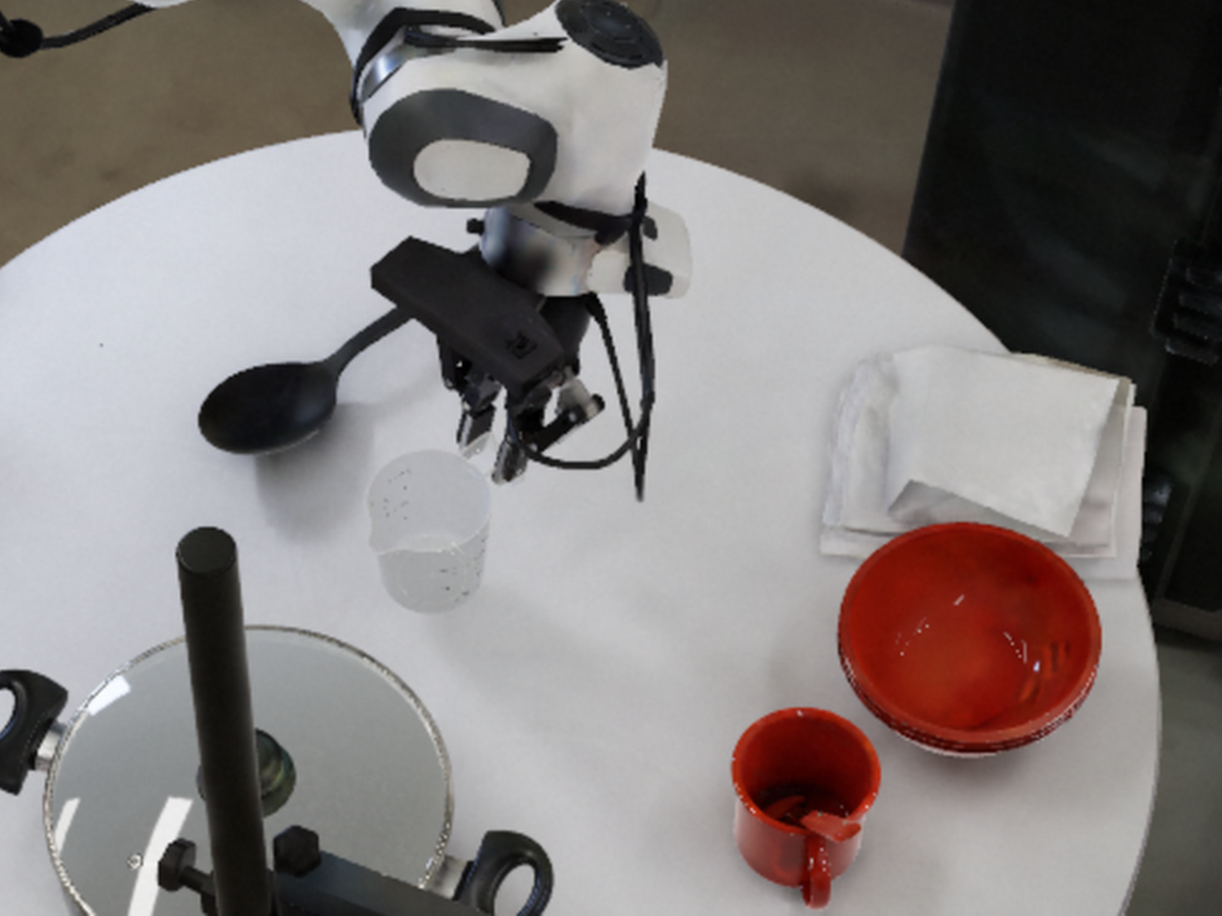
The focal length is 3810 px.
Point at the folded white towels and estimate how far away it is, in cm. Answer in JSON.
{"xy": [1047, 455], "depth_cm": 252.6}
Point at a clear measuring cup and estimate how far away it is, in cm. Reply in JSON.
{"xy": [437, 550], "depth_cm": 241.9}
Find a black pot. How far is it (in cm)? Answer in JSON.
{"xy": [31, 711], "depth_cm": 235.6}
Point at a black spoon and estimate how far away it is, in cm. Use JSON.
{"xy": [289, 405], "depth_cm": 261.8}
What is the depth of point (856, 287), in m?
2.665
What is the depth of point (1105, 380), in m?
2.563
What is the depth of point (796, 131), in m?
3.706
